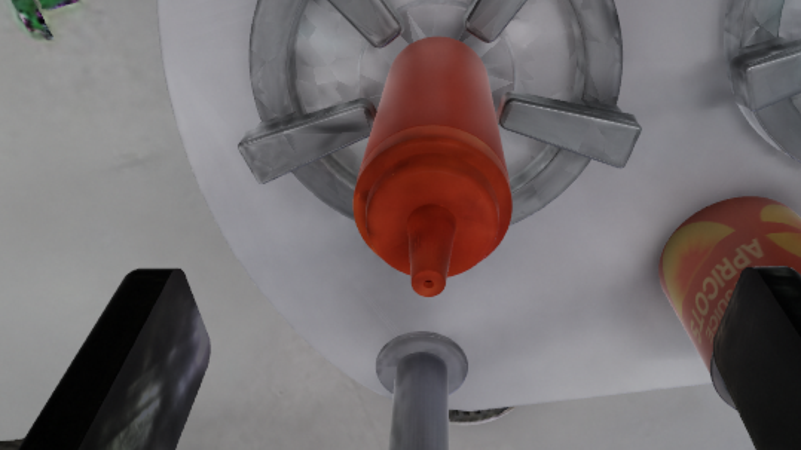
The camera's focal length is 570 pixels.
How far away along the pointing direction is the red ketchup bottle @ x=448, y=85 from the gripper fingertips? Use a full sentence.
The approach-axis offset between the TCP and the red ketchup bottle @ x=448, y=85 is 5.7 centimeters.

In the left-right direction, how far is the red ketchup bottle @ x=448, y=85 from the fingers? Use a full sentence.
The horizontal offset in the image from the tool tip to the red ketchup bottle @ x=448, y=85 is 0.1 centimeters left.

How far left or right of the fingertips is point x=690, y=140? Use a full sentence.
With respect to the gripper tips, the lateral displacement of point x=690, y=140 is 9.5 centimeters right.

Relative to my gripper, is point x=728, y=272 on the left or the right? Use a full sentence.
Relative to the end effector, point x=728, y=272 falls on the right.

